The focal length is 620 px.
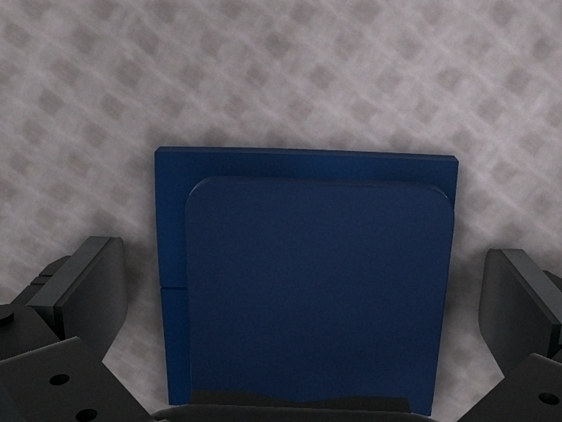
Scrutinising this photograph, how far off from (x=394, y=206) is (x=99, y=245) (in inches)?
2.56

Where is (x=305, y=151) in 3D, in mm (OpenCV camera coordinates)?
(5, -13, 135)

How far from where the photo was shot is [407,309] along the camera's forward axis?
13.9cm

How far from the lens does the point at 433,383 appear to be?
14.5 cm

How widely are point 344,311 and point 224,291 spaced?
0.090 ft

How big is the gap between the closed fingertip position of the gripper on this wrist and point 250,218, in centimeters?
2.7

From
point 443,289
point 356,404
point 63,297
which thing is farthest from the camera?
point 443,289

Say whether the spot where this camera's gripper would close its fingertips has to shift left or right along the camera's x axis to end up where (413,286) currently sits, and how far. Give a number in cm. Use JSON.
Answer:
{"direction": "right", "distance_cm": 2.4}

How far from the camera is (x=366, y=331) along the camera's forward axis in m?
0.141

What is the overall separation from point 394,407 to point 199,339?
6.7 cm

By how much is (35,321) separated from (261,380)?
0.060 m

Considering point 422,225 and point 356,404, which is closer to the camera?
point 356,404

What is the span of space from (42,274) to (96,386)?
61mm

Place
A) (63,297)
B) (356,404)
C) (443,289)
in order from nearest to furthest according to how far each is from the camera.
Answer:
(356,404) → (63,297) → (443,289)

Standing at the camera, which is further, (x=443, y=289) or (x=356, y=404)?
(x=443, y=289)

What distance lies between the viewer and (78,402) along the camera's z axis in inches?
2.98

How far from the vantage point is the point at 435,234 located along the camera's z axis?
13.3 centimetres

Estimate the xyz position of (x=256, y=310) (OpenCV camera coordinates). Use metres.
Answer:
(-0.006, 0.022, 0.141)

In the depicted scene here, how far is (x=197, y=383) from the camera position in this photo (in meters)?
0.148

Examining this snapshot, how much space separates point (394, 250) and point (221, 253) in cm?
3.8

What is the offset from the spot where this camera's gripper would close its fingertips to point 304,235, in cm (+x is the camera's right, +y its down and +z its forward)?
(0.0, -0.9, -2.0)

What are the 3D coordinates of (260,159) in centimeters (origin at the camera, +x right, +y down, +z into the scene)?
(-0.4, -1.1, 13.3)

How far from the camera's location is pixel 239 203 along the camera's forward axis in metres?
0.132

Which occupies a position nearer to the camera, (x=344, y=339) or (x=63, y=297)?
(x=63, y=297)

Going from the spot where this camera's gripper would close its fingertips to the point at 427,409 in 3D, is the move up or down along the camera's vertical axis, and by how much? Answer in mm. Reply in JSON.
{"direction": "down", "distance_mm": 33}

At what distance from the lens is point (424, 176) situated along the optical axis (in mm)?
133

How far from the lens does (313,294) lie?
139mm
